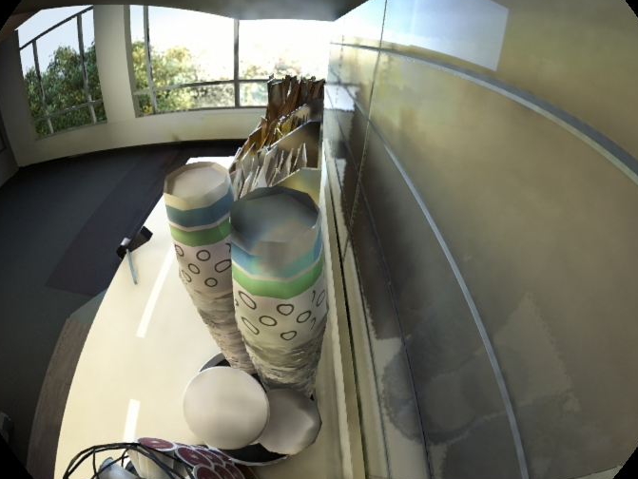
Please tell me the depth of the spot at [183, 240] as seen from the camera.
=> 20.5 centimetres
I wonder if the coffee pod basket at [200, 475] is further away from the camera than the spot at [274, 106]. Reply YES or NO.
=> NO
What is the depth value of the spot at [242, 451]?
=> 33.0 centimetres
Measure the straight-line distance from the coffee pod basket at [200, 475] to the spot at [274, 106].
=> 65.1 centimetres
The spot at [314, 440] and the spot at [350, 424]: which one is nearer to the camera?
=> The spot at [314, 440]
